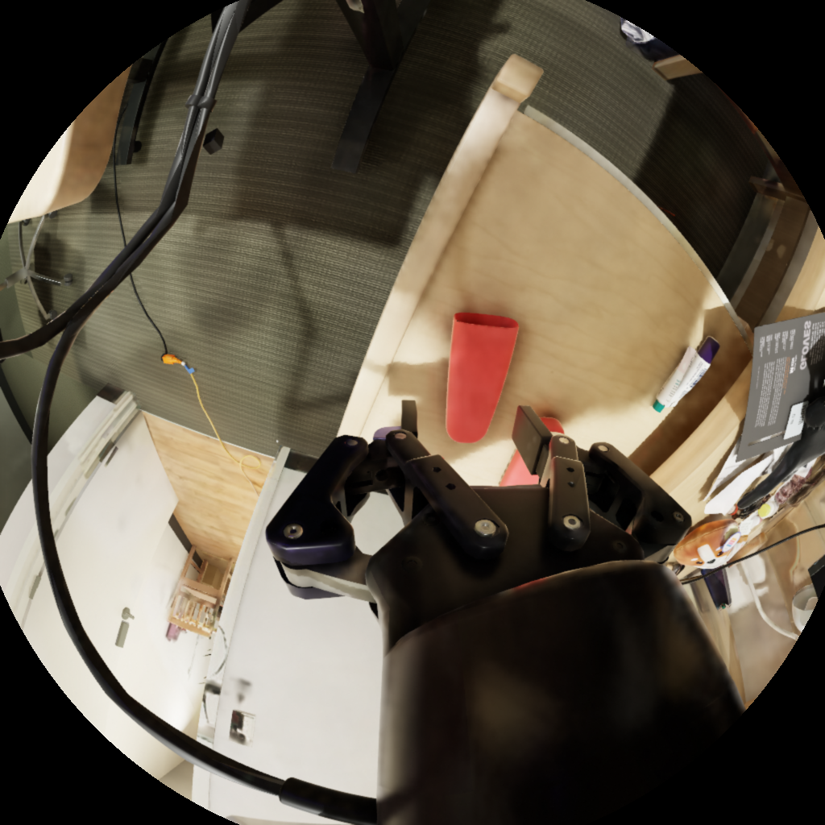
**Question:** Which one is farther, camera-wise: the red case @ (481, 341) or the dark blue case @ (719, 578)?
**Answer:** The more distant is the dark blue case.

**Question:** the depth at the black glove? Give it in millimetres.
**Answer:** 176 mm or so.

**Question:** Width across the red case @ (481, 341), please. Give it in millimetres.
**Answer:** Just about 40 mm.

**Question:** Depth of the white tube @ (665, 393) from the viewer? Give it in millimetres.
**Answer:** Maybe 213 mm.

